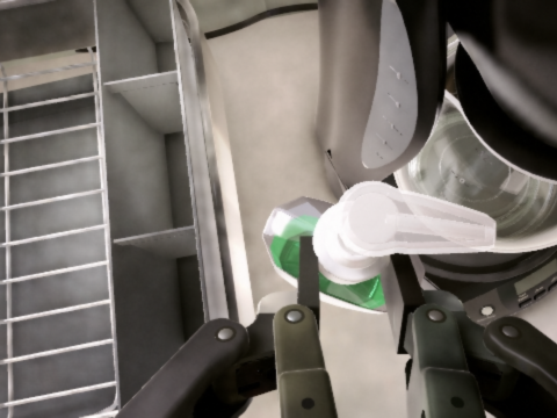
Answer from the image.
- Answer this for the image: the spot at pixel column 234, row 230 closer to the camera than the soap pump bottle at column 357, row 246? Reply YES or NO.
= NO
- In three-dimensional space, how far apart are the spot at pixel column 167, row 402 and the soap pump bottle at column 357, row 246, in mm? Just the number.
= 57
- How far does the spot at pixel column 127, row 200 sit from the spot at pixel column 81, row 143, in mm? Just the number.
= 169
- Looking at this photo, what's the depth of the spot at pixel column 167, row 402, in mm? Just the number.
= 97
- Which of the spot at pixel column 122, row 22 or the spot at pixel column 127, row 200 is the shorter distance from the camera?
= spot at pixel column 127, row 200
- distance camera the spot at pixel column 145, row 132
Report lengths in mm. Just the number.
= 319
- Tell me how far into the scene the spot at pixel column 81, row 143 sits, measured from the camera. Report lengths in mm. Just the number.
= 404
- If I'm looking through this camera, how far away is the spot at pixel column 311, row 246, in mm? Just the number.
= 151
